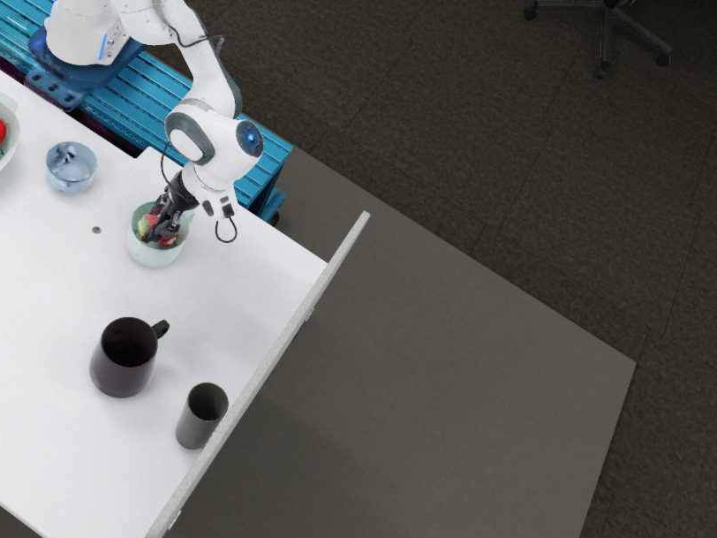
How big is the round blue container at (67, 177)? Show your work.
True size ≈ 11.9 cm
Opposite edges: (71, 141), (71, 193)
Apparent size = 193 - 141 = 52 px
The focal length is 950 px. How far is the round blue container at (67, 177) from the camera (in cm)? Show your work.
Distance from the camera = focal length · true size / apparent size = 950 · 11.9 / 52 = 217.4 cm
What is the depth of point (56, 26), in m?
2.118
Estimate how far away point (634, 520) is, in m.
2.609
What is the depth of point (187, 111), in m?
1.709
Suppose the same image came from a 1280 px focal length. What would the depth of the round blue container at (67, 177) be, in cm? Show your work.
Distance from the camera = focal length · true size / apparent size = 1280 · 11.9 / 52 = 292.9 cm
